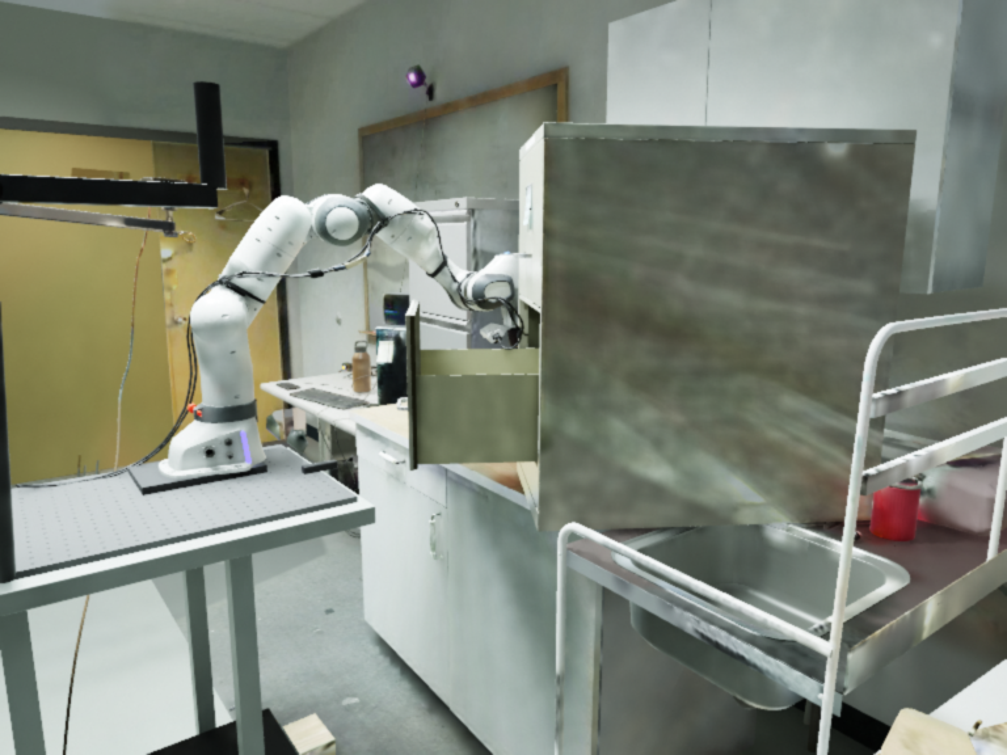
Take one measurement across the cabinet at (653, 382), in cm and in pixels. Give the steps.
True size ≈ 76.9 cm
Endpoints: (651, 528), (659, 124)
Size in the image = √((659 − 651)² + (528 − 124)²) = 404 px
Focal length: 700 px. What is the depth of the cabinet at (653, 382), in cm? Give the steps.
Distance = focal length × true size ÷ size in the image = 700 × 76.9 ÷ 404 = 133.2 cm
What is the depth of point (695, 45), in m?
1.904
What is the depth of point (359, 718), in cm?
217.5
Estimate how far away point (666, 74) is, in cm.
199.0
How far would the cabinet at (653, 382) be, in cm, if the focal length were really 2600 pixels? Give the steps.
Distance = focal length × true size ÷ size in the image = 2600 × 76.9 ÷ 404 = 494.9 cm
